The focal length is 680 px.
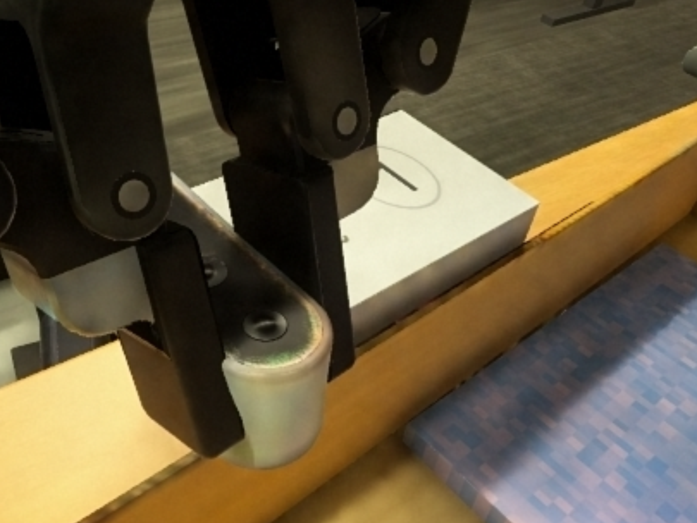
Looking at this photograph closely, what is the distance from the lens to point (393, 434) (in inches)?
11.33

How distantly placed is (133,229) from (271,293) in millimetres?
33

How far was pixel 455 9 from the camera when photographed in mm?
110

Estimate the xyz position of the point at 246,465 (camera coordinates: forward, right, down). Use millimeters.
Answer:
(110, -17, 34)

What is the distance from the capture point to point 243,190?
0.113 metres

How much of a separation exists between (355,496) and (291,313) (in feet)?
0.586

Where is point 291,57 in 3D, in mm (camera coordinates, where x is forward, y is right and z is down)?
(93, -8, -27)

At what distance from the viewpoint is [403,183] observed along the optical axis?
27.2cm

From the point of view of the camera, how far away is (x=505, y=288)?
0.281 metres

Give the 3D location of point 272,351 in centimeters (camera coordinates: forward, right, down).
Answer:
(10.0, -1.1, 1.4)

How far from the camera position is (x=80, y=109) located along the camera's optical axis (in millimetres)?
73

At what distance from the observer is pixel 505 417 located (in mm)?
286

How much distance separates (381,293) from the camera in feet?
0.741

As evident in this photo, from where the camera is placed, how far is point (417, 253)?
0.792 ft

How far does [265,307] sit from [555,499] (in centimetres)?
19.6
